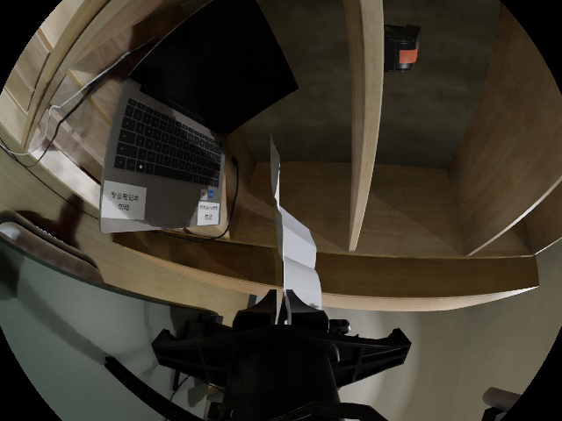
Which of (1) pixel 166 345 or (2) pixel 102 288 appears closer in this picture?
(1) pixel 166 345

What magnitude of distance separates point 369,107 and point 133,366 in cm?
52.6

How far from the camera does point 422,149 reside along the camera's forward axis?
662 mm

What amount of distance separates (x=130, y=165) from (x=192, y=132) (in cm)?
16.5

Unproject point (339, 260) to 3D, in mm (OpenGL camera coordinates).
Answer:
(165, -143, -564)

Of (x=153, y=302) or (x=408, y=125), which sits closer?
(x=153, y=302)

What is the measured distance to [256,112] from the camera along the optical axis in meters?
0.477

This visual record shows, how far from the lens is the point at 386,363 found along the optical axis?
0.326 feet

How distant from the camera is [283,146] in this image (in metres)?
0.844

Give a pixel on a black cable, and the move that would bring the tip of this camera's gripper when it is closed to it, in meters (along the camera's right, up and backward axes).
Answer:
(234,162), offset (-0.129, 0.217, -0.377)

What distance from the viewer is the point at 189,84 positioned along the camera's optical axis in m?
0.297

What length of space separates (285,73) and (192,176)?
0.297 metres

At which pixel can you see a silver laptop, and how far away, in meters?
[156,146], 0.298 meters

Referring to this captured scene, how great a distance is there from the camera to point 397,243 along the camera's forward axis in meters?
0.479

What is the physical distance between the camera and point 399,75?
40.8cm

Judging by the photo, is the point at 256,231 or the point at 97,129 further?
the point at 256,231

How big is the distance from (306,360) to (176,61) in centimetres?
38.2

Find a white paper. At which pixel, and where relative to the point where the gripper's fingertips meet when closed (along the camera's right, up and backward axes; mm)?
(300, 267), offset (34, -17, -168)

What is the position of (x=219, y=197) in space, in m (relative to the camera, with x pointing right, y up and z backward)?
(-0.152, 0.031, -0.499)

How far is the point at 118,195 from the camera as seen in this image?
0.775 ft
